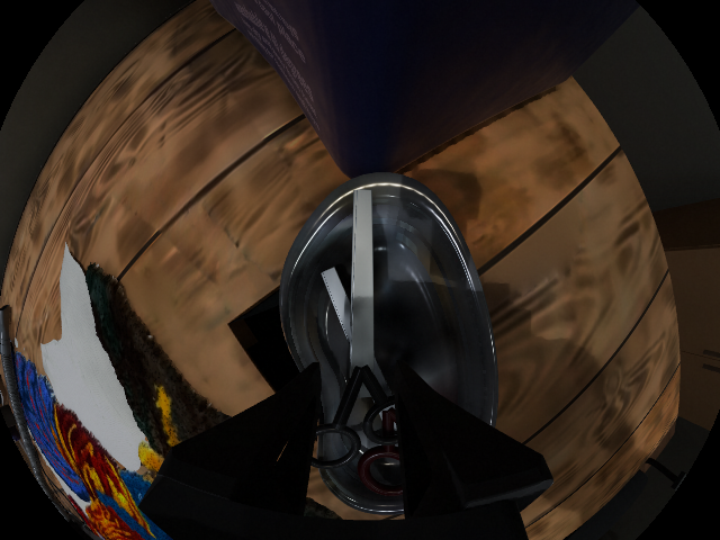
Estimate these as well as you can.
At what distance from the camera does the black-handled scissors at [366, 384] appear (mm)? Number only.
136

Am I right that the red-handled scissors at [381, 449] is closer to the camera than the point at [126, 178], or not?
yes

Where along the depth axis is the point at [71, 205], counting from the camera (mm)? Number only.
184

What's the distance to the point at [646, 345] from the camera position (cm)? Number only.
16.7

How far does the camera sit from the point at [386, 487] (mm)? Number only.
145

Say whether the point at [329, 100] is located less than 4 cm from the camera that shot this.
no

